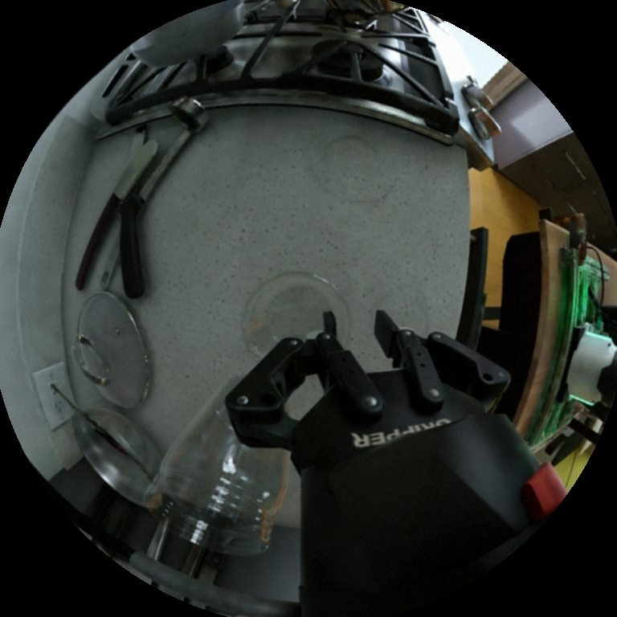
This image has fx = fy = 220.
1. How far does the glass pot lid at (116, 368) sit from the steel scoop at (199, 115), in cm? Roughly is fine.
33 centimetres
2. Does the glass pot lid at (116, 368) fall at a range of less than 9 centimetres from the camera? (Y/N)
N
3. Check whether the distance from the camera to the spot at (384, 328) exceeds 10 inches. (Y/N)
N
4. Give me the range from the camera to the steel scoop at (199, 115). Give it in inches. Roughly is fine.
6 inches
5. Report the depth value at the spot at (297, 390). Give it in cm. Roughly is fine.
23 centimetres
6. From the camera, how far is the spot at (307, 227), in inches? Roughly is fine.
8 inches
